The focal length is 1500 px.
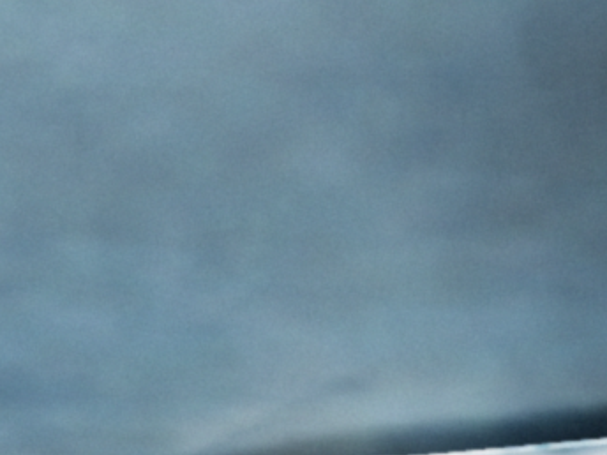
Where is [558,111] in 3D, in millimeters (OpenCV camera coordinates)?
(15, -7, 89)

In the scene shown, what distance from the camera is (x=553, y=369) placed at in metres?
0.11

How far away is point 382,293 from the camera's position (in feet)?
0.33

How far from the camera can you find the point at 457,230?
97 mm

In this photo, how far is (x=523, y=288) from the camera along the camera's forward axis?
10.2 centimetres

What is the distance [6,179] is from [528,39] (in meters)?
0.03

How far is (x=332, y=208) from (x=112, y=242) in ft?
0.05

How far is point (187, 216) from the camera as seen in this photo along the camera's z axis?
0.10m

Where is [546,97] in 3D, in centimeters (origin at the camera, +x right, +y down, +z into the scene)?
(1.4, -0.8, 8.8)

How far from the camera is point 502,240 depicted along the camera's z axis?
0.321 feet

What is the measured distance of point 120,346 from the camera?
0.11 m

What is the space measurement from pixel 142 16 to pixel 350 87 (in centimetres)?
1.3

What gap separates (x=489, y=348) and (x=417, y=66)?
28 mm

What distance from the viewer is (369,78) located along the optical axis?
0.285ft

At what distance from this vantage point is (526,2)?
0.271ft

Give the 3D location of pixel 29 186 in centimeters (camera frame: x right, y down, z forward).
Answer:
(-1.7, -0.3, 9.3)
